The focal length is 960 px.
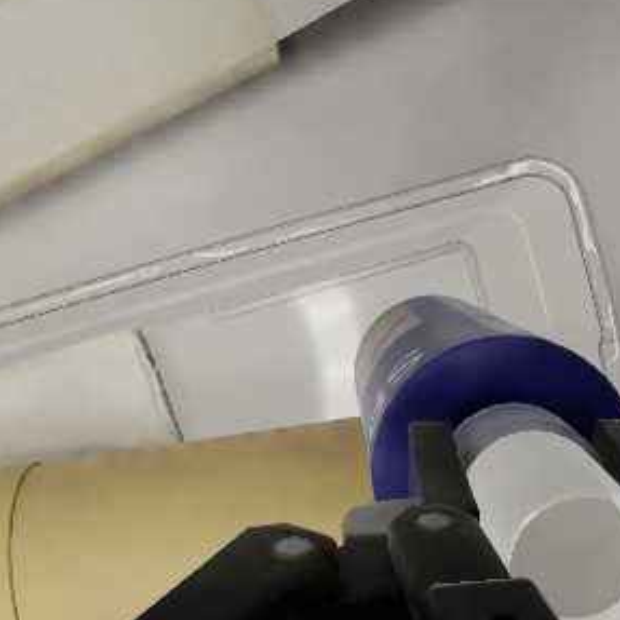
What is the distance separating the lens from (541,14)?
421 mm

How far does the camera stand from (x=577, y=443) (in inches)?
6.07

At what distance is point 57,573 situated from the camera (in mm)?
348

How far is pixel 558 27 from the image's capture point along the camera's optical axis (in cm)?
42.1

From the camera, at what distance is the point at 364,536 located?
5.08 inches

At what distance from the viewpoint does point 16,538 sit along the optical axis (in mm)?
354

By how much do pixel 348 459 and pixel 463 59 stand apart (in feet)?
0.61

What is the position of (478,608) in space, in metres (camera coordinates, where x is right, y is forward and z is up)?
(0.017, 0.093, -0.030)

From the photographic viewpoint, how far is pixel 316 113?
1.400ft

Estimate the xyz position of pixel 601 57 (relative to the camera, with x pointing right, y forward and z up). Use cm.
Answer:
(12.7, 42.1, 10.9)

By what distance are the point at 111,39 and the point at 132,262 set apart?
0.319ft

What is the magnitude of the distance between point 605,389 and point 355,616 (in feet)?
0.27

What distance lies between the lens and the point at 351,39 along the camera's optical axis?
0.42 m

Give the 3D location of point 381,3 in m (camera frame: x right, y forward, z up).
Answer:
(0.031, 0.423, 0.132)

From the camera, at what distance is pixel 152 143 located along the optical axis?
0.43m
